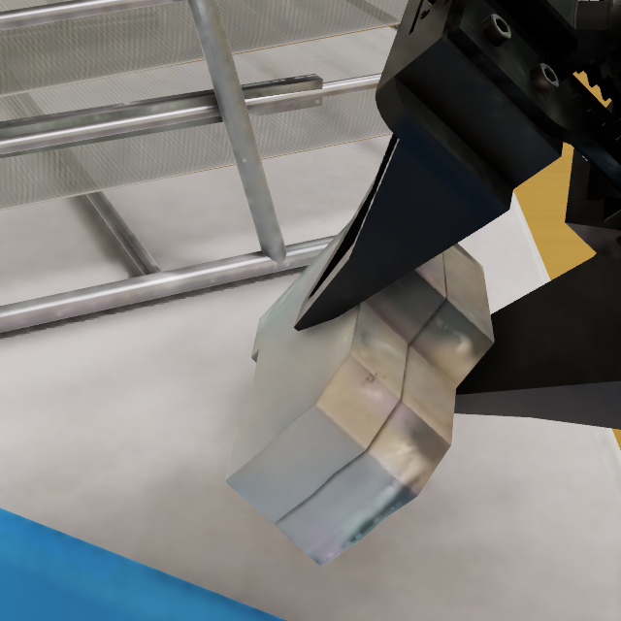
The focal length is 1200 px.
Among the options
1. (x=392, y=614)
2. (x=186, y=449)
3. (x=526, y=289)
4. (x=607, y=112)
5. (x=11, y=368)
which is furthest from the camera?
(x=526, y=289)

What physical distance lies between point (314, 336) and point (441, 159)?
2.84 inches

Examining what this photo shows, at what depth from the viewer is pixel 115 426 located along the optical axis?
14.83 inches

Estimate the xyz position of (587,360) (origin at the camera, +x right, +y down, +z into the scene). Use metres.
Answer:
(0.056, 0.010, 0.242)

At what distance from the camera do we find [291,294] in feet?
0.991

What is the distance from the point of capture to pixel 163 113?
405 millimetres

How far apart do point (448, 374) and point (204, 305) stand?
195 millimetres

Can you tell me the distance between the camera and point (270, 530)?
0.339 meters

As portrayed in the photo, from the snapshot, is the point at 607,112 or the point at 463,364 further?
the point at 463,364

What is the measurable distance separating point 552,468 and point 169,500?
116 mm

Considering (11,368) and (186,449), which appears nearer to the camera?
(186,449)

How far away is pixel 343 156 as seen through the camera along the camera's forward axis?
551 millimetres

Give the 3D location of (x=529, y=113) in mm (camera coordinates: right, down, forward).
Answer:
(37, -33, 203)

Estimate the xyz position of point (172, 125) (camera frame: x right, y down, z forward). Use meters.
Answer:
(-0.047, -0.063, 0.409)

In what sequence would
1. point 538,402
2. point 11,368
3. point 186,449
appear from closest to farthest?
point 538,402
point 186,449
point 11,368

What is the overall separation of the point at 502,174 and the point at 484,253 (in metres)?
0.270

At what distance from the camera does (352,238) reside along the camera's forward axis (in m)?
0.264

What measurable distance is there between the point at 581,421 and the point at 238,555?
11.9 cm

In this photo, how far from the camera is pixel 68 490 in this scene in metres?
0.351

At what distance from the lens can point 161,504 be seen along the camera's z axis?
34.7 cm

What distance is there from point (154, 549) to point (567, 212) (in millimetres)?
161

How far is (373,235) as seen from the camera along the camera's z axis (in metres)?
0.229

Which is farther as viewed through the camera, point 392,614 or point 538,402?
point 392,614
